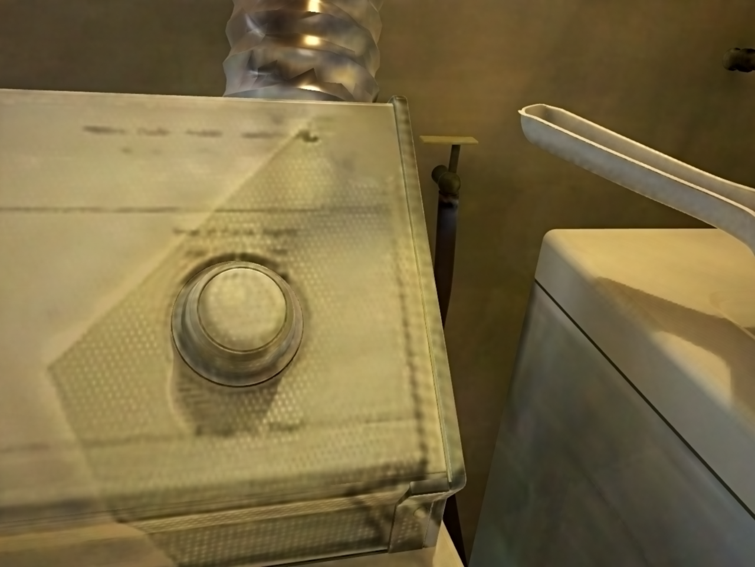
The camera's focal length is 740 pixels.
the dryer knob @ (257, 328) or the white dustpan nearer to camera
Tell me briefly.
Answer:
The dryer knob is closer.
Grasp planning: width of the dryer knob @ (257, 328)? [inches] Tell me briefly.
Answer:
I'd estimate 1.9 in.
